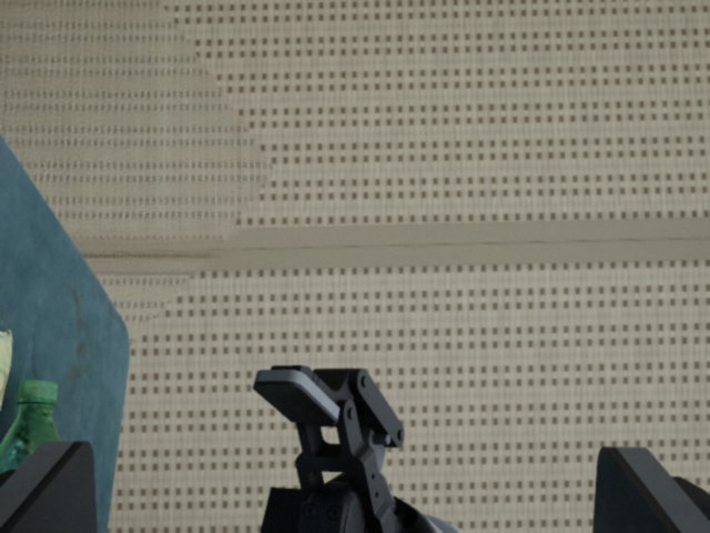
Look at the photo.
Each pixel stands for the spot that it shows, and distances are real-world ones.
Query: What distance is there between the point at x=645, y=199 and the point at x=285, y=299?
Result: 61 centimetres
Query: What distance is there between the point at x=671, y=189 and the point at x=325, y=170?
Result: 57 centimetres
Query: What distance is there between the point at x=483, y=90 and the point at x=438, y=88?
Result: 7 centimetres
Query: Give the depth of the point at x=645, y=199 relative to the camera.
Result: 137 centimetres
